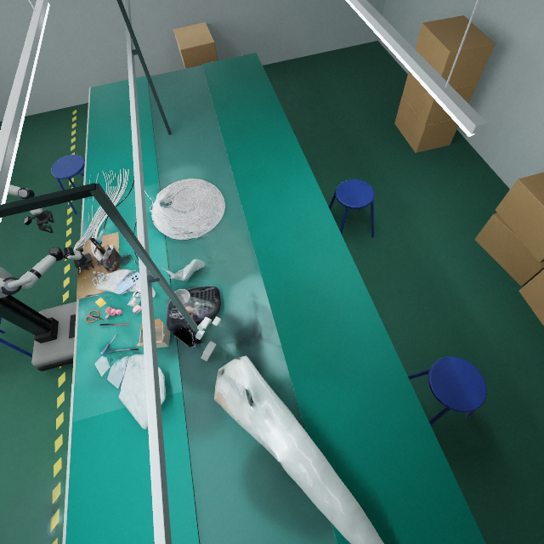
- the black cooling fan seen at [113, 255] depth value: 2.16 m
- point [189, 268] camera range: 2.05 m
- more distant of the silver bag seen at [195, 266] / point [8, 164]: the silver bag seen at [195, 266]
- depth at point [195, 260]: 2.08 m
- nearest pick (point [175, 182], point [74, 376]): point [74, 376]
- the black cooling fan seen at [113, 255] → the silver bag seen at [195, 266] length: 0.55 m
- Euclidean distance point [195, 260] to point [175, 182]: 0.84 m
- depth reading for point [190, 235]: 2.28 m
